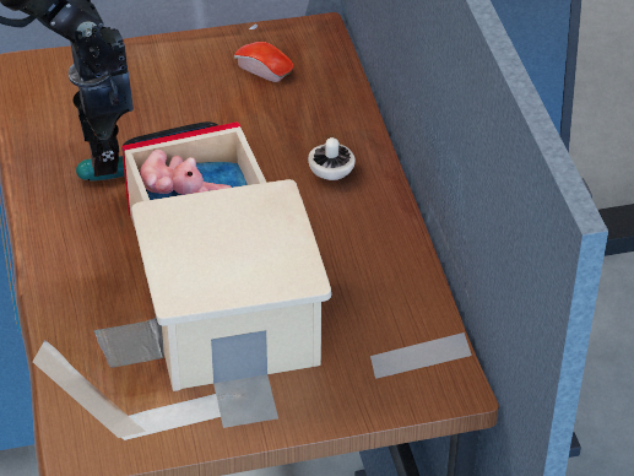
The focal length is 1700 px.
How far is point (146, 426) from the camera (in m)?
1.475
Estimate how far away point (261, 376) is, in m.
1.515
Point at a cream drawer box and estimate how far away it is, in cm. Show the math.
Position in the image: (263, 253)
Edges: (152, 297), (323, 267)
Size in pixels = √((323 − 152)² + (297 − 267)²) = 174 px
Actual size ≈ 15.0 cm
Depth = focal length × actual size / size in pixels = 1700 × 15.0 / 174 = 146.6 cm
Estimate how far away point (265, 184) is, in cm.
154.1
